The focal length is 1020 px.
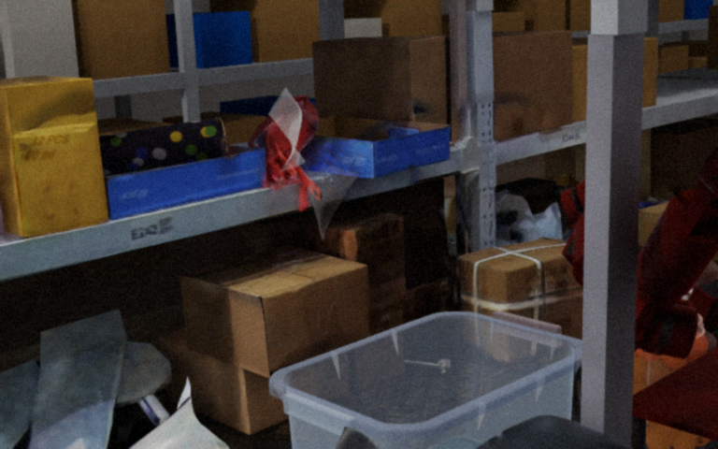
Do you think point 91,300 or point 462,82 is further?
point 91,300

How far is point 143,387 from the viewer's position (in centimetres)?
176.1

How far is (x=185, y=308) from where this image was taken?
6.005ft

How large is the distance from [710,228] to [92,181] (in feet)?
2.962

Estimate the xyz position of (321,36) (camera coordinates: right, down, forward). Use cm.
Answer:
(-9.0, -44.9, 242.6)

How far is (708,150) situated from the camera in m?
3.120

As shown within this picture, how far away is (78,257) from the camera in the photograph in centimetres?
150.8

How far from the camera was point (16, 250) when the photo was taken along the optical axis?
1437 mm

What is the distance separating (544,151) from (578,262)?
3.510 ft

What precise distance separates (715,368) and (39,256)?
941mm

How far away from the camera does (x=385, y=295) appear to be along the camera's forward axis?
195.8 cm

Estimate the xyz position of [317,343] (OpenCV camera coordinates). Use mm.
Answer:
(-72, 206, 1762)

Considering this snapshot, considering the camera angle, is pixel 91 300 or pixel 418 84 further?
pixel 91 300

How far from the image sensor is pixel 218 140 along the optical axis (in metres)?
1.671

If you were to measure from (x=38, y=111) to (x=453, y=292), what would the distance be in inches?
46.21

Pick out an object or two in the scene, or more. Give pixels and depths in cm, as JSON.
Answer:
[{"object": "grey slab", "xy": [81, 396], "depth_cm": 168.4}, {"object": "shelf rack", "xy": [474, 122], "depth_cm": 213.8}]

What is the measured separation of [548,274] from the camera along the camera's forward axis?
6.825 ft

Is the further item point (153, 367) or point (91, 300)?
point (91, 300)
